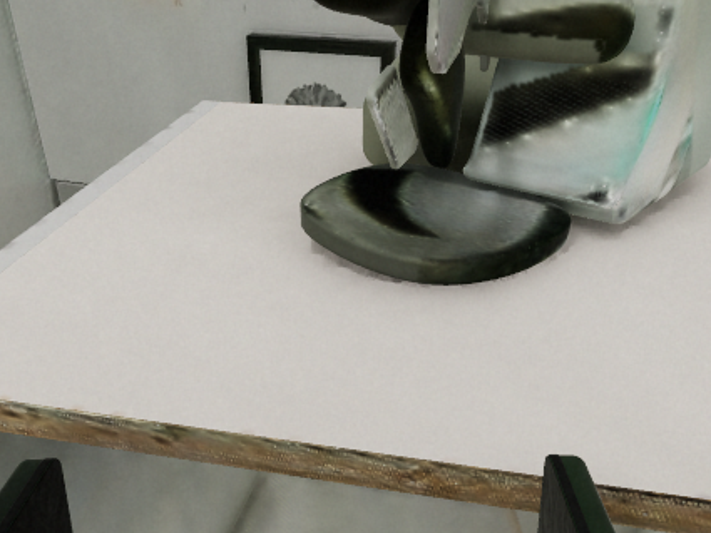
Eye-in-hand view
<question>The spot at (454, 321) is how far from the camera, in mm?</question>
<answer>Approximately 270 millimetres</answer>
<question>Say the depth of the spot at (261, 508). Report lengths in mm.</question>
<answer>Approximately 602 millimetres</answer>
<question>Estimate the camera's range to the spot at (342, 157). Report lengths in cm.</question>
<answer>Approximately 40.8 centimetres</answer>
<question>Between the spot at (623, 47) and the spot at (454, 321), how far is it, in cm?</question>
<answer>Approximately 11.5 centimetres</answer>
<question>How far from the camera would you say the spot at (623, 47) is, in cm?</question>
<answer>Approximately 28.2 centimetres</answer>
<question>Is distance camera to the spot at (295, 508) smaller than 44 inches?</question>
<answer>Yes</answer>
